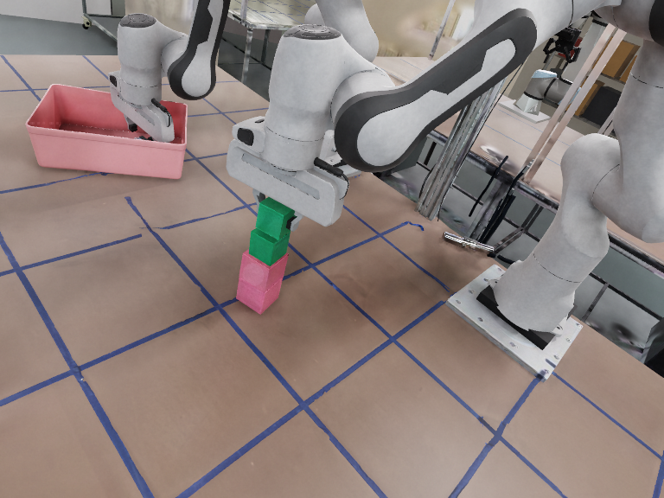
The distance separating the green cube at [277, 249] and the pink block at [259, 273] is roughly 2.2 in.
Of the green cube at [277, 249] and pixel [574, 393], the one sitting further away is pixel [574, 393].
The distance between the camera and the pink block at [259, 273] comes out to 28.4 in.
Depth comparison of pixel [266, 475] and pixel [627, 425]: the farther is pixel [627, 425].
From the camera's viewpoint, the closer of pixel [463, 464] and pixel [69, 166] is pixel [463, 464].
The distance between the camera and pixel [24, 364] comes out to 23.4 in.
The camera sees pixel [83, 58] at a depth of 56.8 in.
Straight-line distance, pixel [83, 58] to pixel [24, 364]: 49.6 in.
